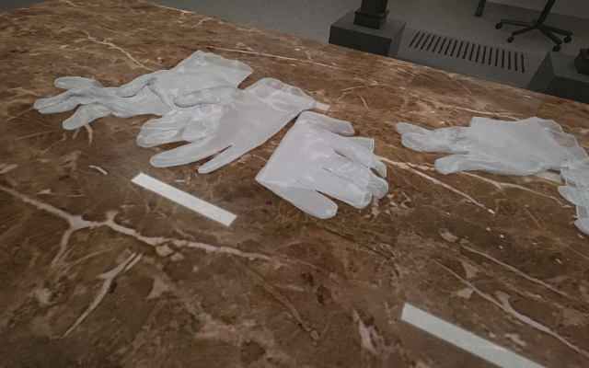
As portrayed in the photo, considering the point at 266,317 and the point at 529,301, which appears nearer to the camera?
the point at 266,317

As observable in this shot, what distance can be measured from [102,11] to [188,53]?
0.298m

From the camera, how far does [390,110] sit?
456mm

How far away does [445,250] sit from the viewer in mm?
286

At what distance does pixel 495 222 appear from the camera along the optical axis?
0.314 m

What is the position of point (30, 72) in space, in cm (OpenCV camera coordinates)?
(-39.3, -16.7, 47.6)

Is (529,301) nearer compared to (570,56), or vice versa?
(529,301)

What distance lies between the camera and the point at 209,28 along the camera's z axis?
0.646 metres

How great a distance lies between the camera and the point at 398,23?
749mm

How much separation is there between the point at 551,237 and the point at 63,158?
1.647ft

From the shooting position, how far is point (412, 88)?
0.509m

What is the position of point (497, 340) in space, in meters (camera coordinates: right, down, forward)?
(0.147, 0.114, 0.231)

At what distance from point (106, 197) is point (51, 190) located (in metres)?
0.055

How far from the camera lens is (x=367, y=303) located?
24.6cm

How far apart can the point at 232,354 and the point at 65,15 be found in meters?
0.768

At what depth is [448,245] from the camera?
0.953 ft

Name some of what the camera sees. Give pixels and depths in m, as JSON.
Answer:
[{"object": "white glove", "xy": [272, 105], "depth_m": 0.439}]
